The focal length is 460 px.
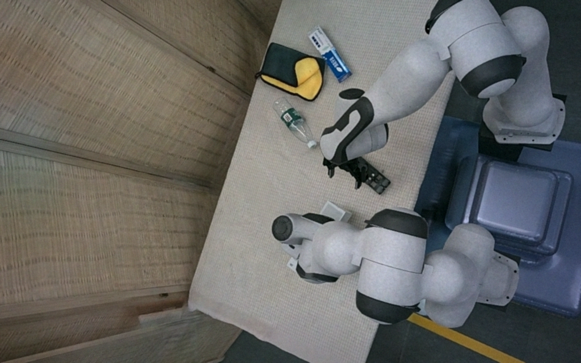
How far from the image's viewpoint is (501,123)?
1.33 metres

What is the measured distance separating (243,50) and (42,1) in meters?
1.05

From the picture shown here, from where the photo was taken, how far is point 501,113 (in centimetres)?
125.4

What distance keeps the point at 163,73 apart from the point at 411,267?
3.753 ft

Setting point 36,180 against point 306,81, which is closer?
point 36,180

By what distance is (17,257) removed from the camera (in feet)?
4.03

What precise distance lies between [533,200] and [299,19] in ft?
3.45

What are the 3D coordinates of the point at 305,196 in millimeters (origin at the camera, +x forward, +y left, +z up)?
(1655, -55, -55)

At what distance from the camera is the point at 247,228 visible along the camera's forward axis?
68.00 inches

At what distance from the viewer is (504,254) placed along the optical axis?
1364 millimetres

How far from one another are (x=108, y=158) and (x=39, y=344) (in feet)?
2.11

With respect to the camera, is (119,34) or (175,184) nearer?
(119,34)

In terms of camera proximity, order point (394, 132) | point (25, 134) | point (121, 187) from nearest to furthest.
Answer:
point (25, 134) → point (394, 132) → point (121, 187)

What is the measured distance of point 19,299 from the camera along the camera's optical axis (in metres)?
1.19

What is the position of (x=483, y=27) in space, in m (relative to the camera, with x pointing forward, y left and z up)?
(0.804, -0.340, 0.272)

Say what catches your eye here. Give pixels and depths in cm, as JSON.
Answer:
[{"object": "clear plastic bottle", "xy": [302, 132], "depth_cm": 163.2}]

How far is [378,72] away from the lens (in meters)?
1.61

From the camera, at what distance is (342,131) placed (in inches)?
42.31
